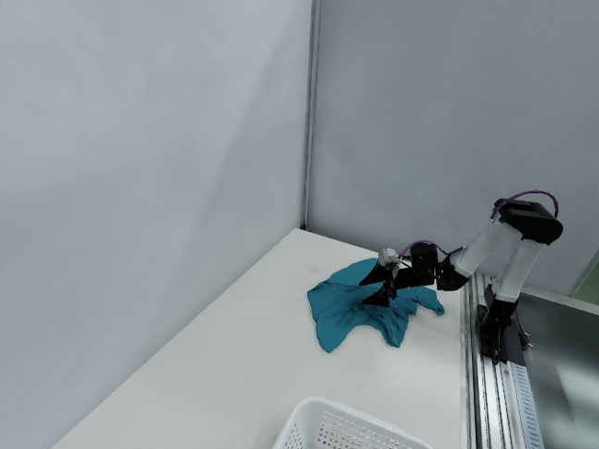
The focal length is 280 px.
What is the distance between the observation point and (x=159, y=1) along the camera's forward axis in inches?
20.37

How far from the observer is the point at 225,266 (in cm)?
88.4

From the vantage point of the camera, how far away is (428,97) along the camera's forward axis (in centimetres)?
84.5

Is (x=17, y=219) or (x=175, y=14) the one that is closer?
(x=17, y=219)

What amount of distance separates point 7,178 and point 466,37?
100.8cm

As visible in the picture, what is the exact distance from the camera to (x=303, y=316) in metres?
0.825

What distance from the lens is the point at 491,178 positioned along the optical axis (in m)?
0.841

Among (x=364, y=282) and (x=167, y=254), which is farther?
(x=364, y=282)

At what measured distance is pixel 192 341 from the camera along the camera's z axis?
30.07 inches

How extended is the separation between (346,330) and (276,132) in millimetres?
631

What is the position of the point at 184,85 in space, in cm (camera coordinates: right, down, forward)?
(-20.3, -26.6, 59.9)

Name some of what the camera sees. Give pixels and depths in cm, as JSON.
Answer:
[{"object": "white plastic basket", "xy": [311, 414], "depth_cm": 52.2}]

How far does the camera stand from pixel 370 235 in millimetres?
1169

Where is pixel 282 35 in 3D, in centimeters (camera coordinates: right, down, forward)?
(-3.0, -51.9, 80.5)

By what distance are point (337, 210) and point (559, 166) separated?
795mm

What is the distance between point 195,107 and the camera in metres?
0.635

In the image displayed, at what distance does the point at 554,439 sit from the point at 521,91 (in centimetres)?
88.8

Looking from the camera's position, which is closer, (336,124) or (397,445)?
(397,445)
